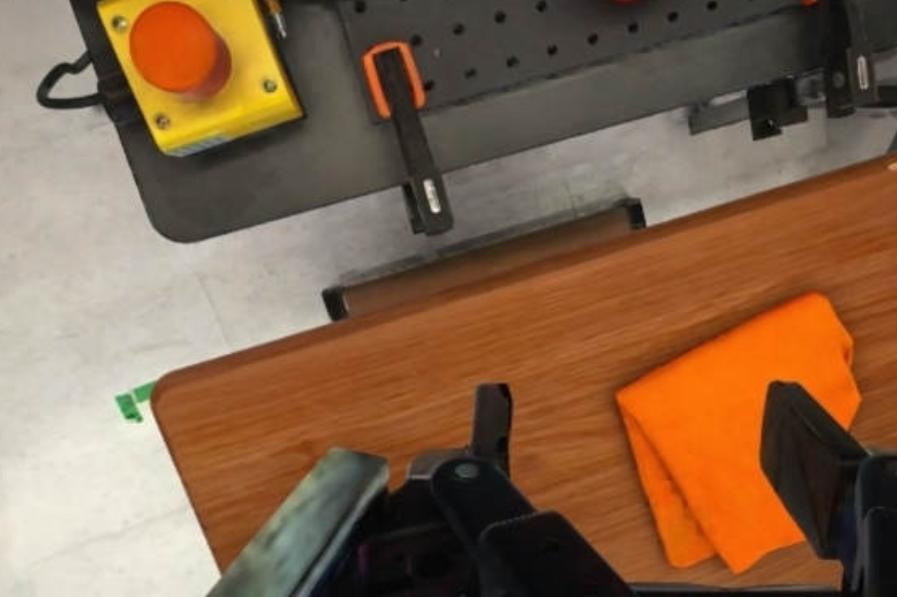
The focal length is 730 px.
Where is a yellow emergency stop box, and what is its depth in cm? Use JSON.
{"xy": [216, 23], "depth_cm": 35.9}
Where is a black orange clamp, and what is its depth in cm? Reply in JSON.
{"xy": [839, 28], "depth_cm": 43.1}
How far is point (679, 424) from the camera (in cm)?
47.7
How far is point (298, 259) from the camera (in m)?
1.168
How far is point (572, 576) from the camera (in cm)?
8.9
